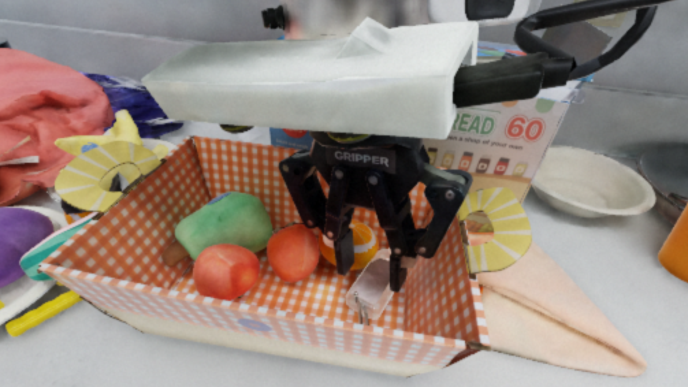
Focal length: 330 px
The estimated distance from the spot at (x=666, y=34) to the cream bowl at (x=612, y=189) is twenty-three centimetres.
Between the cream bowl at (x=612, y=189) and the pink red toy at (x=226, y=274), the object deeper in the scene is the cream bowl.
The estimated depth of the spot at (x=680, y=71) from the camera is forty-eight centimetres.
